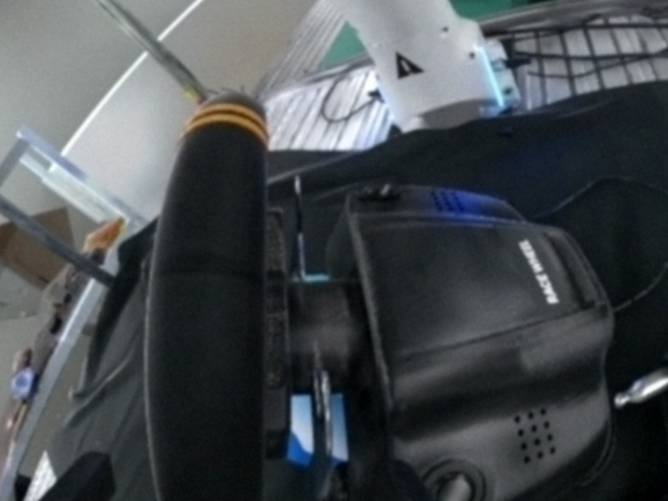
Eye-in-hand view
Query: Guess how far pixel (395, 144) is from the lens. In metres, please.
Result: Approximately 0.440 metres.
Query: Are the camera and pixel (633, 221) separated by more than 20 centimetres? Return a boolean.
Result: True
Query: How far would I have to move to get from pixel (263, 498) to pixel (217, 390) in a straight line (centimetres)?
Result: approx 4.1 centimetres
